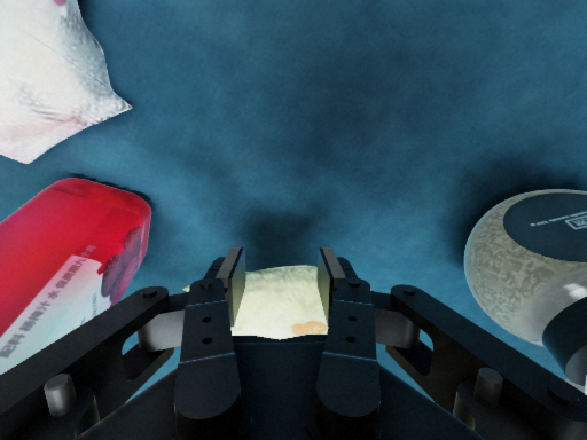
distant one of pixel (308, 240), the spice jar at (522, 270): pixel (308, 240)
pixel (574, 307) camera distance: 14.5 cm
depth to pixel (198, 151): 18.7 cm
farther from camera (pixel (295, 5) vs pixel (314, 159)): pixel (314, 159)
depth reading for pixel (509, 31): 15.0 cm
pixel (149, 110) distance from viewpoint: 17.2 cm
